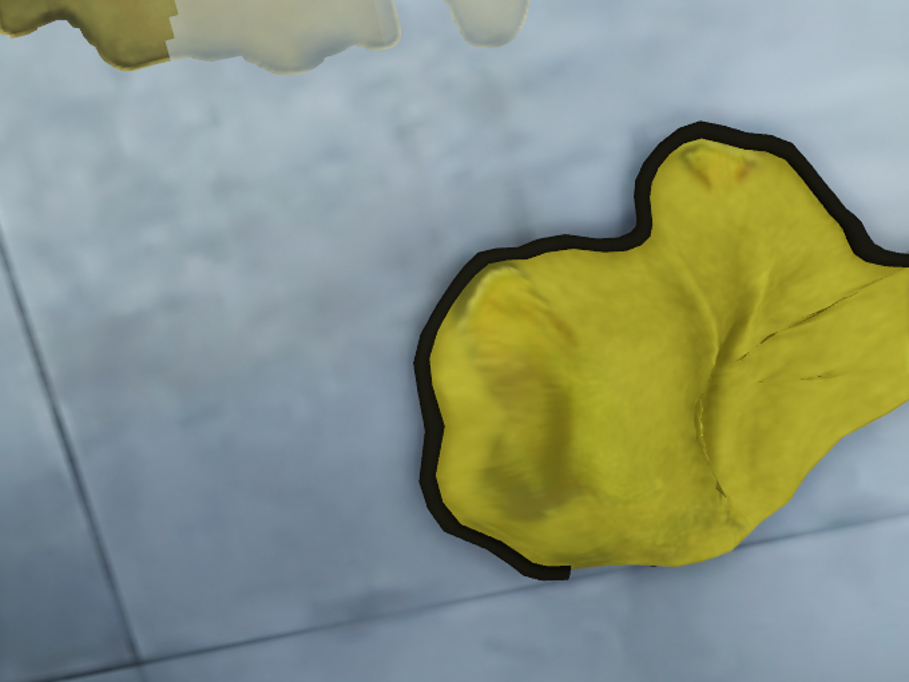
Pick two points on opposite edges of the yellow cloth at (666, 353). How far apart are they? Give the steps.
Actual span ≈ 20.7 cm
Edges: (440, 526), (852, 212)
Span in pixels = √((852 - 440)² + (526 - 212)²) = 518 px
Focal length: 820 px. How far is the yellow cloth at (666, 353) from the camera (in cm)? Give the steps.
Distance = focal length · actual span / span in pixels = 820 · 20.7 / 518 = 32.8 cm
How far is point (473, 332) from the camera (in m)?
0.33
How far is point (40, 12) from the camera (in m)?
0.32
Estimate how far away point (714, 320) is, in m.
0.32
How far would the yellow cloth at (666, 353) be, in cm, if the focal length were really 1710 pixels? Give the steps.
Distance = focal length · actual span / span in pixels = 1710 · 20.7 / 518 = 68.3 cm
